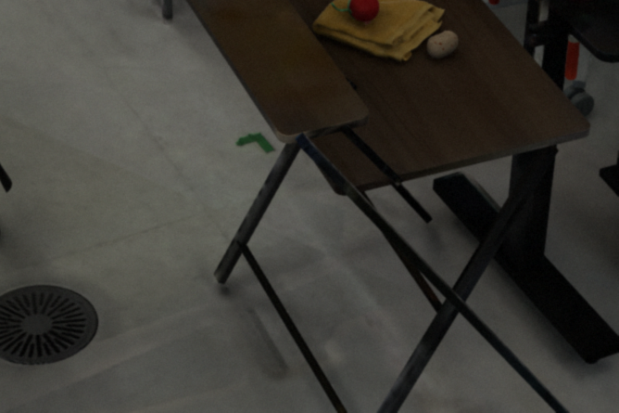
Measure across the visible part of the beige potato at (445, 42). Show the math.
Real span ~ 5.5 cm
Edge pixels: (428, 50), (457, 38)
Apparent span = sqrt((457 - 428)**2 + (50 - 38)**2) = 31 px
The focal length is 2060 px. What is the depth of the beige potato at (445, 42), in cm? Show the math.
Depth = focal length * real span / apparent span = 2060 * 5.5 / 31 = 365.5 cm
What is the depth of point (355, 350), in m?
3.937
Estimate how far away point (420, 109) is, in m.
3.360
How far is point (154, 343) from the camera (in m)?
3.948
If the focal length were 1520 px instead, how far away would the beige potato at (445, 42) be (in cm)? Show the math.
Depth = focal length * real span / apparent span = 1520 * 5.5 / 31 = 269.7 cm
